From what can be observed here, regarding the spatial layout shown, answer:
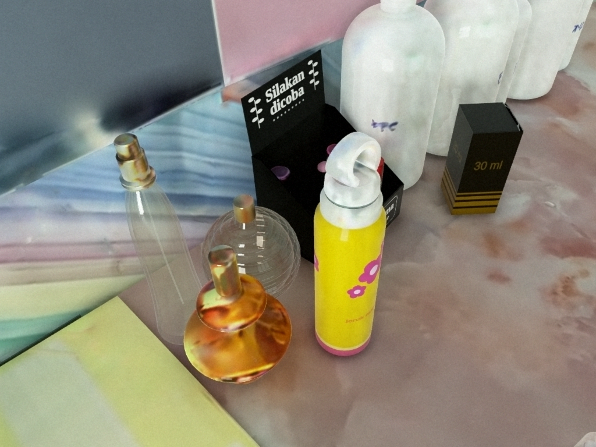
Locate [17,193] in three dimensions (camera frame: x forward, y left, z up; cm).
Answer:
(34.0, 19.4, 2.1)

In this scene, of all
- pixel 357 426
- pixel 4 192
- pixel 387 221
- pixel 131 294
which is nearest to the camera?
pixel 4 192

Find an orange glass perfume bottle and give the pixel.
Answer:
(249, 315)

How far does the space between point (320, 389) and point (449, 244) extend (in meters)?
0.199

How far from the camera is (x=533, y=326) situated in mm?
417

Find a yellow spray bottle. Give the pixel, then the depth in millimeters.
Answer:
(336, 254), 314 millimeters

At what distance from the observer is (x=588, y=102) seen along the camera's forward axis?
0.656m

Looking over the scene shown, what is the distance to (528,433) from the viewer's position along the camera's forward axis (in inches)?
13.95

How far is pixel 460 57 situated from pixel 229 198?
27.2 cm

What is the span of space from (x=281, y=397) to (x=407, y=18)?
335 mm

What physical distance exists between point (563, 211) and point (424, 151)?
0.516 ft

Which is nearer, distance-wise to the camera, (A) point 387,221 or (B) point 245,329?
(B) point 245,329

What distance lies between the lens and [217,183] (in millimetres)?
470

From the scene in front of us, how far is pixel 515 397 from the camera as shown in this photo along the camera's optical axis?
0.374 m

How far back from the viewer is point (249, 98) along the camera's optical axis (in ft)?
1.326

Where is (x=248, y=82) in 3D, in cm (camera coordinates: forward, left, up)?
(43.1, 4.3, 12.3)

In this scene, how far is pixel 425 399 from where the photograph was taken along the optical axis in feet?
1.229

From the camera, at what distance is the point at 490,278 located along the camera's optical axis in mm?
454
